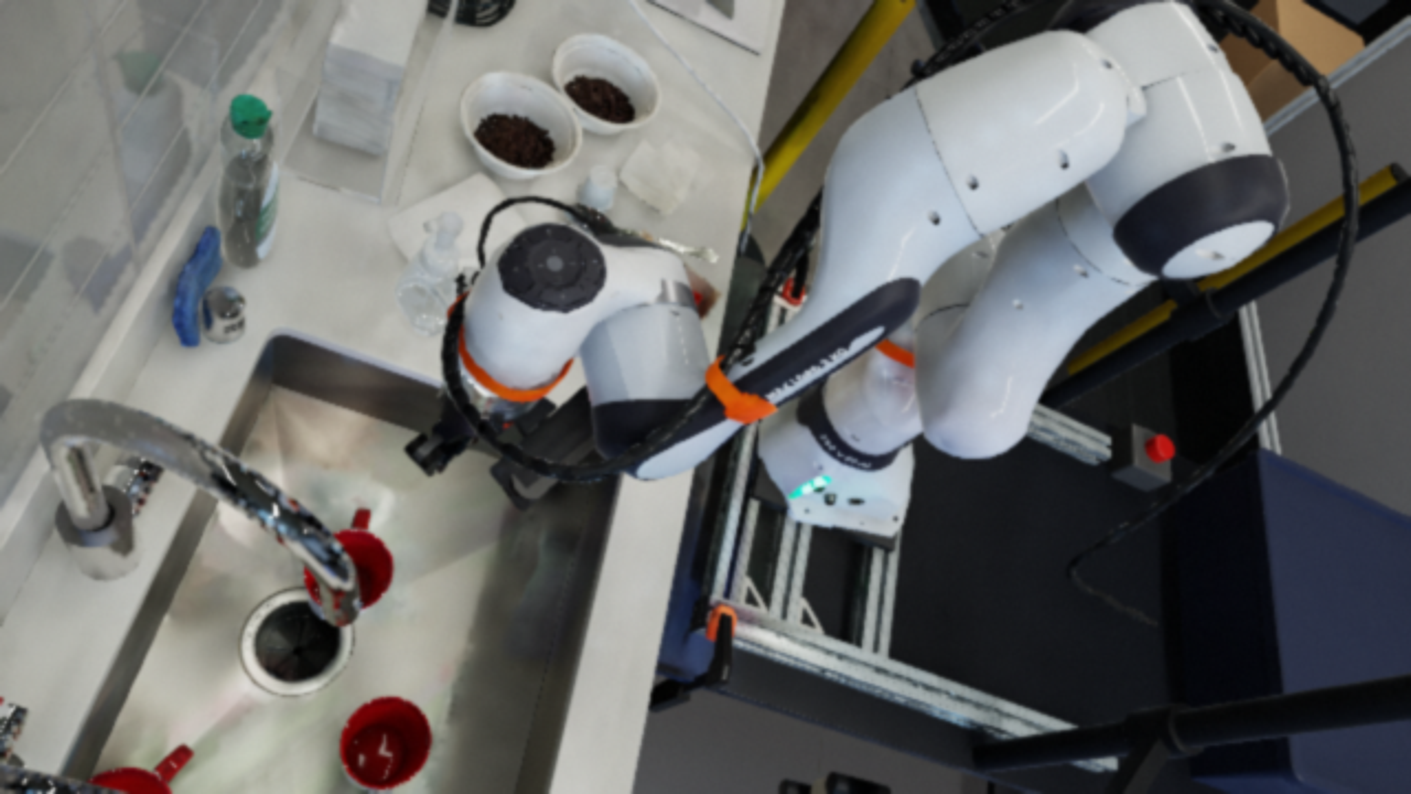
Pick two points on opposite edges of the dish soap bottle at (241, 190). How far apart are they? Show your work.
Actual size: about 5.9 cm
Opposite edges: (216, 190), (279, 190)
Size in the image = 279 - 216 = 63 px
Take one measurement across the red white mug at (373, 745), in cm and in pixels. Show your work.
Actual size: about 9.1 cm
Opposite edges: (339, 745), (429, 745)
Size in the image = 429 - 339 = 90 px
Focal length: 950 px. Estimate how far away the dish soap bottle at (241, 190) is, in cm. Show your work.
Distance = focal length * actual size / size in the image = 950 * 5.9 / 63 = 89.0 cm
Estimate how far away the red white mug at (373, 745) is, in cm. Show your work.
Distance = focal length * actual size / size in the image = 950 * 9.1 / 90 = 96.1 cm
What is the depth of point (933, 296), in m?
0.933
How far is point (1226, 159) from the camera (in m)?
0.581
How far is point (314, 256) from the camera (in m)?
1.063
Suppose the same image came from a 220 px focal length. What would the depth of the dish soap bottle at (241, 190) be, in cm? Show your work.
Distance = focal length * actual size / size in the image = 220 * 5.9 / 63 = 20.6 cm
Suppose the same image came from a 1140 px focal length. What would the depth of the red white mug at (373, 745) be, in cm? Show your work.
Distance = focal length * actual size / size in the image = 1140 * 9.1 / 90 = 115.3 cm
